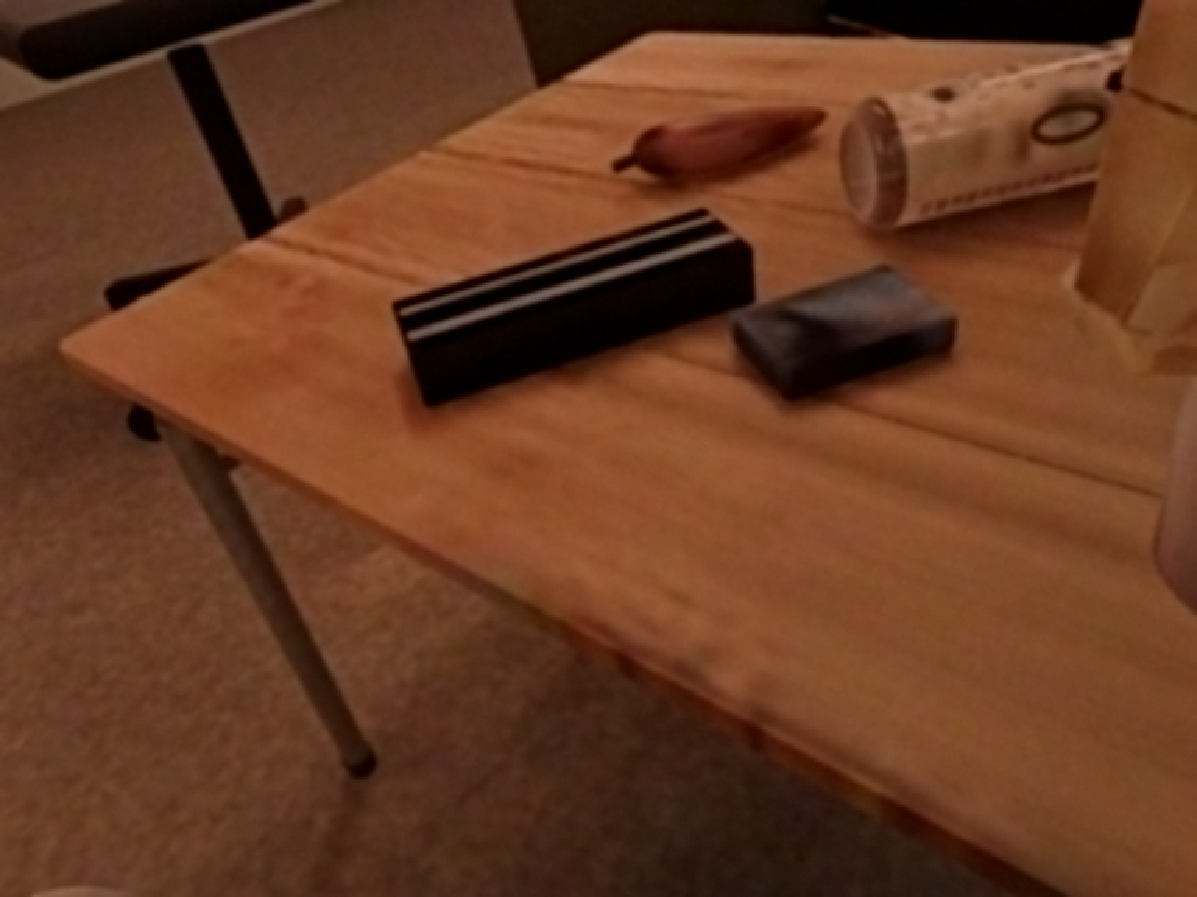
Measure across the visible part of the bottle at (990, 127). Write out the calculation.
Actual size ≈ 6.4 cm
Opposite edges: (978, 71), (1007, 200)
Apparent size = sqrt((1007 - 978)^2 + (200 - 71)^2) = 132 px
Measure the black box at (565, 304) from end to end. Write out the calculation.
Actual size ≈ 16.4 cm
Opposite edges: (408, 355), (749, 245)
Apparent size = sqrt((749 - 408)^2 + (355 - 245)^2) = 358 px
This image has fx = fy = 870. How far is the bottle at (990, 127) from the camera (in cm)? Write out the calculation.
Distance = focal length * actual size / apparent size = 870 * 6.4 / 132 = 42.2 cm
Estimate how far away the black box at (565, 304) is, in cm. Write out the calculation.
Distance = focal length * actual size / apparent size = 870 * 16.4 / 358 = 39.9 cm
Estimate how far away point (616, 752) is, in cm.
75.4
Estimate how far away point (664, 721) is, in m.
0.770
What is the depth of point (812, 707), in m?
0.247
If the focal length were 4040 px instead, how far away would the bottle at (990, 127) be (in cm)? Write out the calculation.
Distance = focal length * actual size / apparent size = 4040 * 6.4 / 132 = 195.9 cm
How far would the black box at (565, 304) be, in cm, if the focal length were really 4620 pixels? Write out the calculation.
Distance = focal length * actual size / apparent size = 4620 * 16.4 / 358 = 211.6 cm
